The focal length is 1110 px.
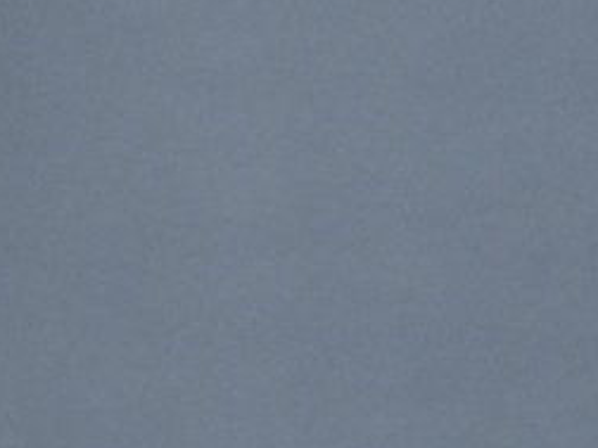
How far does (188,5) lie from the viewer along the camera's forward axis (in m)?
0.23

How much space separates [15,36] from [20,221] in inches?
1.59

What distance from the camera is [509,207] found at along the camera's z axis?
0.688ft

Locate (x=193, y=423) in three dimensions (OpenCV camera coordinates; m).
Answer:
(-0.022, 0.042, 0.242)

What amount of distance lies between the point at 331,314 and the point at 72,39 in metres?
0.08

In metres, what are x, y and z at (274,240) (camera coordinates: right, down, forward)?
(-0.005, 0.003, 0.228)

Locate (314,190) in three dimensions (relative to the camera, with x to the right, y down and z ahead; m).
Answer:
(0.003, -0.007, 0.223)

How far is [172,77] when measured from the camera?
229 millimetres

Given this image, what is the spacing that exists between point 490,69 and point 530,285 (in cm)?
4.2

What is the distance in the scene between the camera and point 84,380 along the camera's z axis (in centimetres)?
24.9

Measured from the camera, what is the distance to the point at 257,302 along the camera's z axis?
0.759 feet

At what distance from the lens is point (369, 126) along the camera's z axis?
0.22 metres

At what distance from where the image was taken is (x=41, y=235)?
0.809ft

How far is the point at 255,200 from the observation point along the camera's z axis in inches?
8.96

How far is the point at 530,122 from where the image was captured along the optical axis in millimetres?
206

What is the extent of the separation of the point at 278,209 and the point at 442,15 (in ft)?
0.17

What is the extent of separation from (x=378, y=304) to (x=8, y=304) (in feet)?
0.28

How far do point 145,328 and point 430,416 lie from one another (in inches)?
2.51
